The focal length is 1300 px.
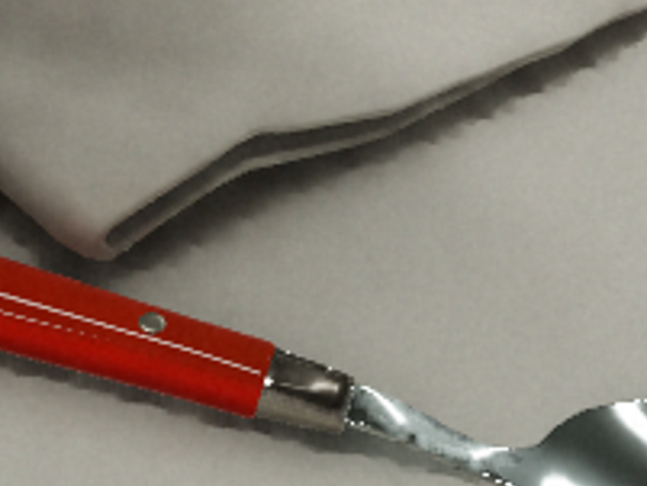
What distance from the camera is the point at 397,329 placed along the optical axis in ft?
0.799

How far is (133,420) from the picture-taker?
0.211 m

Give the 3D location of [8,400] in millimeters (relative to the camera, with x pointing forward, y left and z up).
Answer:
(209, 51, -25)

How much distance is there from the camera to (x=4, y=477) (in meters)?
0.196

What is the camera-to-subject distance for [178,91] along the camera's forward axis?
0.823ft

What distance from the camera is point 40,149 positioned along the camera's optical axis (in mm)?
233

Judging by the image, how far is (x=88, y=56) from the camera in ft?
0.910

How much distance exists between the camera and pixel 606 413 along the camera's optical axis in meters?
0.229

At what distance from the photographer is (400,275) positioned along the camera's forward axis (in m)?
0.257

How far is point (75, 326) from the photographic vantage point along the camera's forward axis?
0.210 metres
